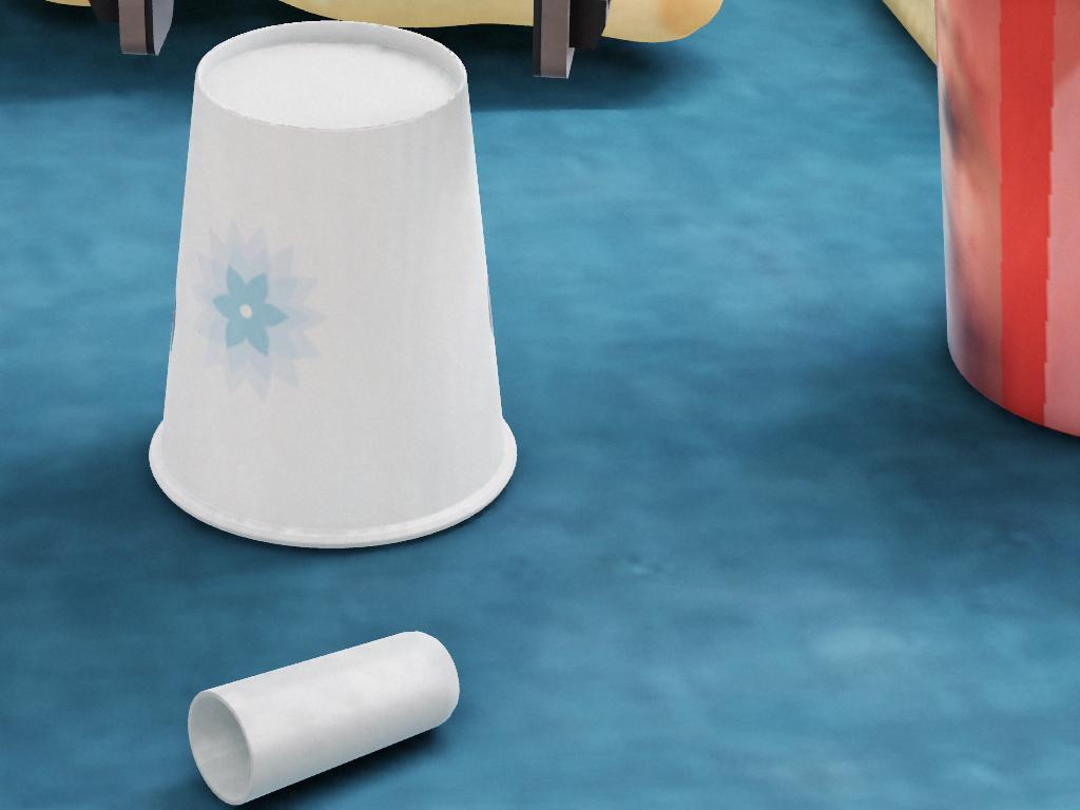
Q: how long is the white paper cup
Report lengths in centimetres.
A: ~10.6 centimeters
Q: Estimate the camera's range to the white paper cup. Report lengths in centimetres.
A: ~84.8 centimeters
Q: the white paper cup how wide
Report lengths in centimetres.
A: ~6.2 centimeters
